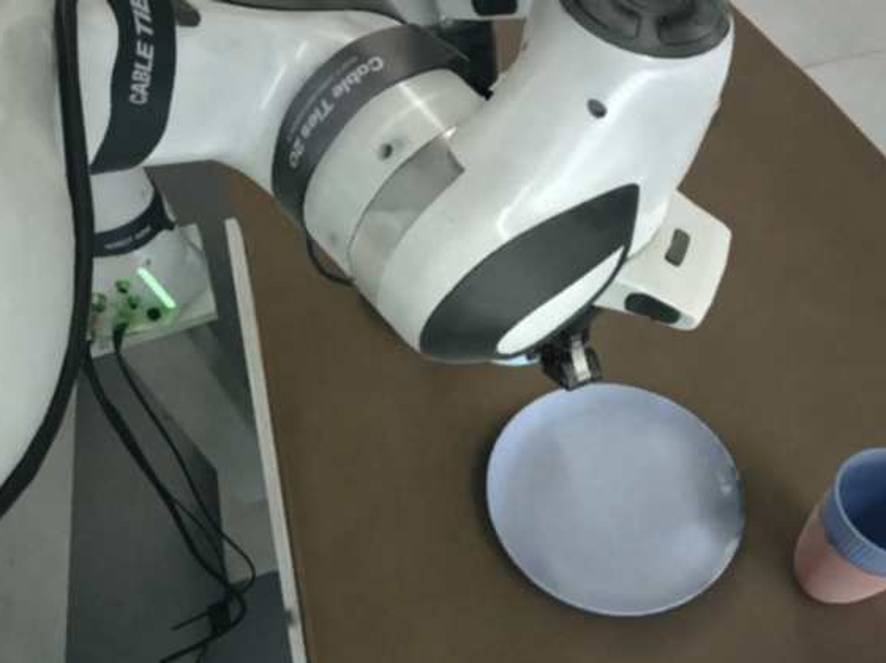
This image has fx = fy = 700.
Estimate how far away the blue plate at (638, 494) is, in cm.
61.0
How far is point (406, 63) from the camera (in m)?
0.27
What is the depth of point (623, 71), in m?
0.24
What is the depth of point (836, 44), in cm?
103.1
